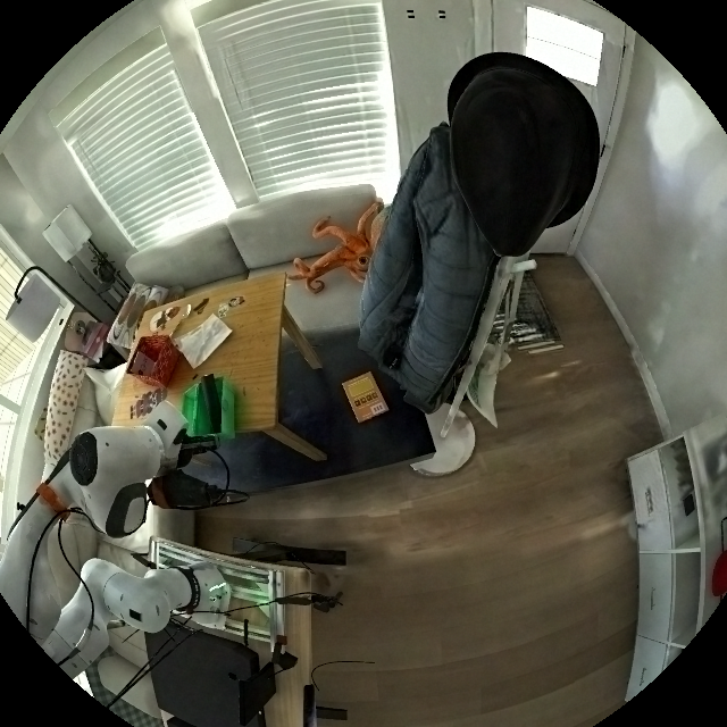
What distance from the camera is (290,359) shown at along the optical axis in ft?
4.46

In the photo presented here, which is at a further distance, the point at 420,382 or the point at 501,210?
the point at 420,382

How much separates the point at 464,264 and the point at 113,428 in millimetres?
612

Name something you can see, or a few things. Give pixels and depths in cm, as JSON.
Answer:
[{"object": "black hat", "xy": [548, 140], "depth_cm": 18.4}, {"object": "blue jacket", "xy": [429, 215], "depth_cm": 44.6}, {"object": "bag", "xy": [485, 402], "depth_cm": 85.2}, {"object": "white coat stand", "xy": [459, 444], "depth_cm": 143.1}]

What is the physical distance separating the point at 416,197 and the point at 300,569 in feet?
3.08

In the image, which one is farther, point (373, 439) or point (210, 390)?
point (373, 439)

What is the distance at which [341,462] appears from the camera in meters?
1.09

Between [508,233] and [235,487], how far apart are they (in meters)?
1.25

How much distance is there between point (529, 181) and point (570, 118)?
0.10 metres

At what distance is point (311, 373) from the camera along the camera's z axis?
1306mm

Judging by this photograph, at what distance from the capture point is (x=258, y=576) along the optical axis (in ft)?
2.13

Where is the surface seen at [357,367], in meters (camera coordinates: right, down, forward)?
(-0.027, 0.017, 1.290)

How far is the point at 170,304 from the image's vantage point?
90.0 cm

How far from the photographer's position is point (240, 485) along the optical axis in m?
1.09

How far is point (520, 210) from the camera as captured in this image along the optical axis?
263mm

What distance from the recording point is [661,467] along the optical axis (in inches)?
33.10

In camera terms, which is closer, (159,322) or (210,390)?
(210,390)

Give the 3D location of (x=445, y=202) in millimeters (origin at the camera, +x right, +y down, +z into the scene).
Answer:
(131, -255, 410)
